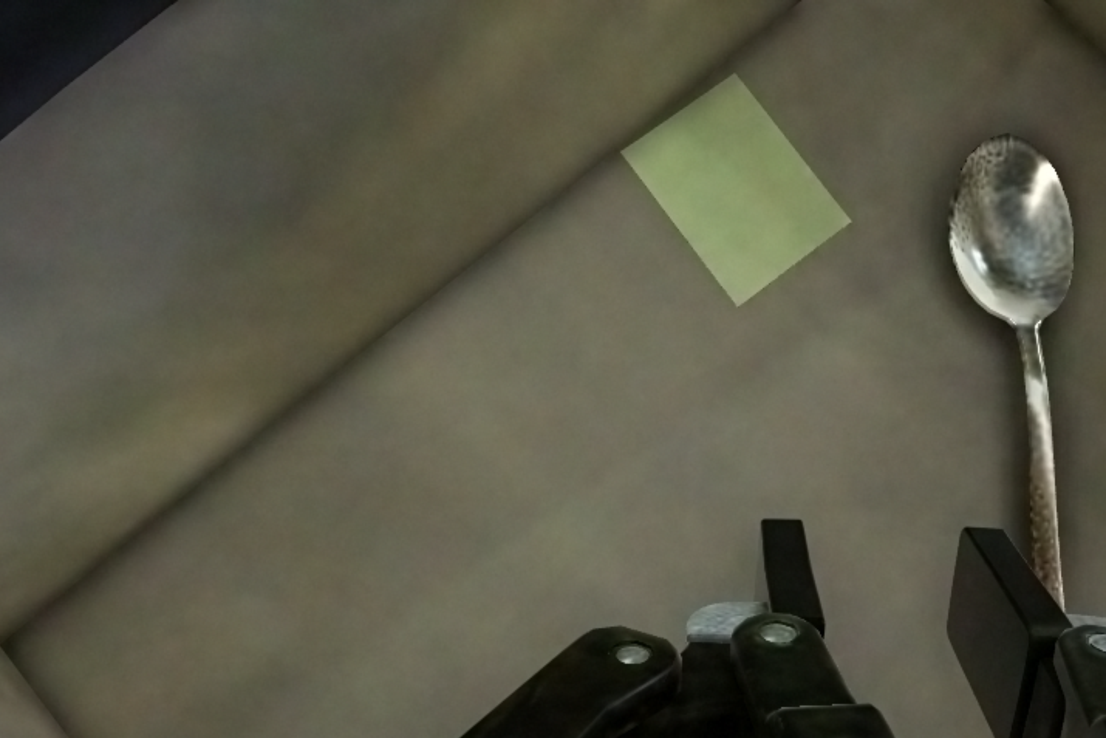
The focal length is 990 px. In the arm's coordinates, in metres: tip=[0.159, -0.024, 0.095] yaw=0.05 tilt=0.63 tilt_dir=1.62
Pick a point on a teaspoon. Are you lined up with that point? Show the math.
Teaspoon: at (1010, 262)
Going straight down, the gripper lands at: (825, 612)
Offset right in the picture ≈ 0.045 m
Offset up in the picture ≈ 0.087 m
Picture right, in the arm's axes = (cos(yaw), sin(yaw)) = (cos(0.05), sin(0.05)) = (0.999, 0.050)
Picture up, in the arm's axes = (-sin(yaw), cos(yaw)) = (-0.050, 0.999)
Move = offset right · picture right + offset up · picture up = 0.045 · (0.999, 0.050) + 0.087 · (-0.050, 0.999) = (0.041, 0.089) m
New position = tip + move = (0.159, -0.024) + (0.041, 0.089) = (0.200, 0.065) m
Length of the move = √(0.041² + 0.089²) = 0.098 m
Lined up (within 0.02 m)? 0.098 ≥ 0.02, so no
